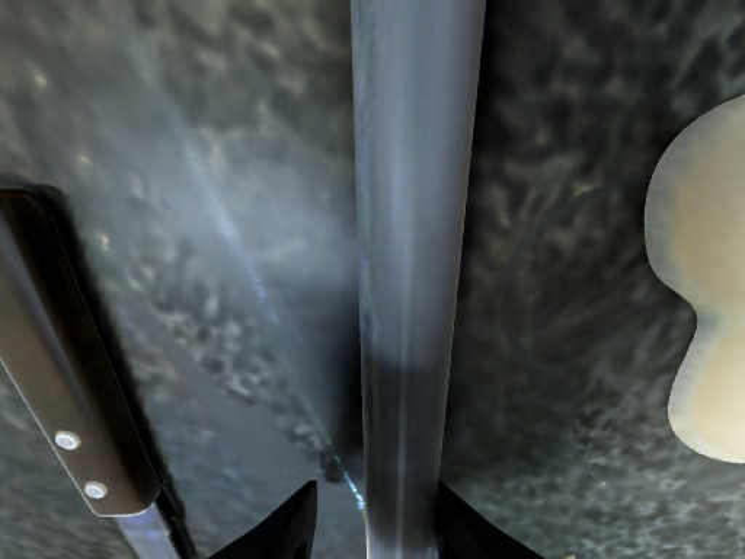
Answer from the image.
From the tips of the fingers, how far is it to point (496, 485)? 5.0 centimetres.
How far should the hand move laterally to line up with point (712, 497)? Right 13.7 centimetres.
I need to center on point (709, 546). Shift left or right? Right.
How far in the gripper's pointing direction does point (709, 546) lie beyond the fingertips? 2.3 centimetres.
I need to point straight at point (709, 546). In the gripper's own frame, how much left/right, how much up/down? Right 14.9 centimetres, down 4.0 centimetres.
